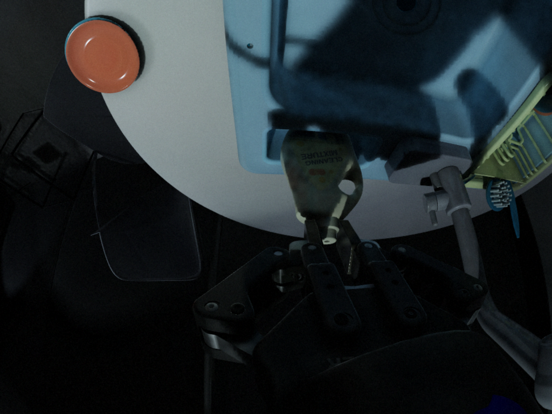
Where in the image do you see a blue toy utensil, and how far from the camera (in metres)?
[494,202], 0.213 metres

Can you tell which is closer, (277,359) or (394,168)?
(277,359)

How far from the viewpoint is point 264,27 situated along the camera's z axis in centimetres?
10.9

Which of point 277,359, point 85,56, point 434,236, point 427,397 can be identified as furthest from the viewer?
point 434,236

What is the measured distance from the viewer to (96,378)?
3.168ft

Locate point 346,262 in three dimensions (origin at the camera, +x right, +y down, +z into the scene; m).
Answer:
(0.043, 0.034, 0.144)

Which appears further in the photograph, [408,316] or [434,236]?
[434,236]

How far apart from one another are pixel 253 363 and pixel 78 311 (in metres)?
1.903

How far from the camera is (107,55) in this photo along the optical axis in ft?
0.617

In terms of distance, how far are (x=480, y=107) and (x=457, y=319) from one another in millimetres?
207

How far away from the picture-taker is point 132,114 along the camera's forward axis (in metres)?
0.278

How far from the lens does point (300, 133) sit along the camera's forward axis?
0.192 meters

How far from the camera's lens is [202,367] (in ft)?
2.885

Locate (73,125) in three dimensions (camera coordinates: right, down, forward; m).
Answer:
(-0.676, -0.273, 0.606)

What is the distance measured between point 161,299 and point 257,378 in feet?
4.013

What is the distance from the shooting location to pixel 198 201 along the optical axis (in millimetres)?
495

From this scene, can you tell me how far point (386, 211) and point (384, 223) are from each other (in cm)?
7.4

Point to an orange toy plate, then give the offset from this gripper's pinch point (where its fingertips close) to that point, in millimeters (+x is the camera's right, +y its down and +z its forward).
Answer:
[96, 56], offset (-231, -181, 13)

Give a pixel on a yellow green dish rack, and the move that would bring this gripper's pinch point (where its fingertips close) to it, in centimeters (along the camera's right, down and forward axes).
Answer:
[497, 164], offset (23.8, -7.0, 4.5)

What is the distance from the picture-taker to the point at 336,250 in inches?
39.86
